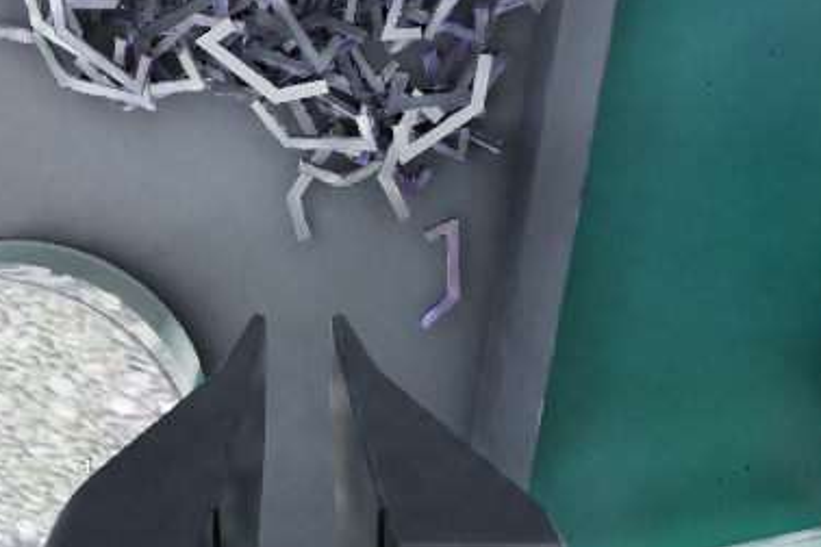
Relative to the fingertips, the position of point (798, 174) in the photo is higher.
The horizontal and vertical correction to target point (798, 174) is 154 millimetres right and 20 millimetres up.
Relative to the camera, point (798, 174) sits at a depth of 243 millimetres.
